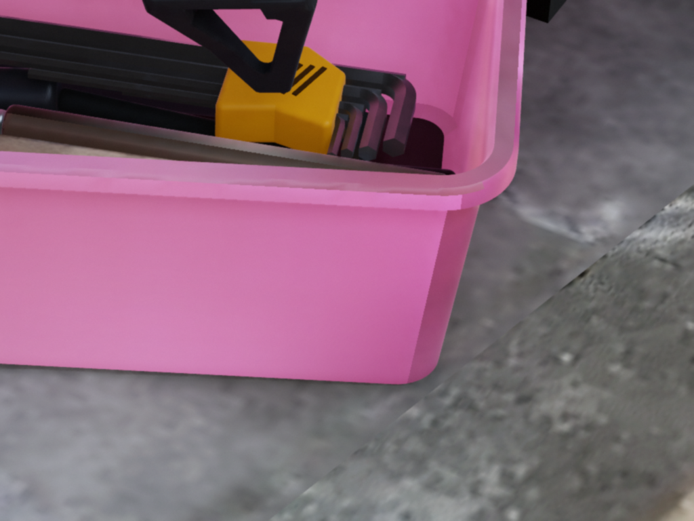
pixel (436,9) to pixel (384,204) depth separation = 0.166 m
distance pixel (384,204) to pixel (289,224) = 0.041 m
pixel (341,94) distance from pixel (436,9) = 0.059 m
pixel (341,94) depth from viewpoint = 1.143 m
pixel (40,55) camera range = 1.157 m
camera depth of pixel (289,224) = 1.022 m
